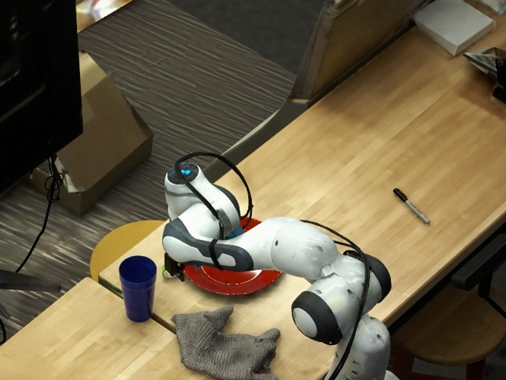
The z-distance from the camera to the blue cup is 15.4 feet.
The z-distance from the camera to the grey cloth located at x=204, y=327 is 15.2 feet.
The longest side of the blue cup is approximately 0.5 feet.
